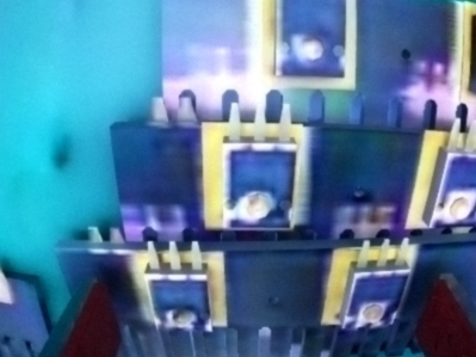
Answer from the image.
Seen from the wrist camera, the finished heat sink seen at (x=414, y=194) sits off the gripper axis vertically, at 1 in up.
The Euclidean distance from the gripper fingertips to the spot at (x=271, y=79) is 2 in.
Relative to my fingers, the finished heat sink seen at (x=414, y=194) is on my right.
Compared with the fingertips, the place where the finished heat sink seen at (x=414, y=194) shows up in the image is higher.
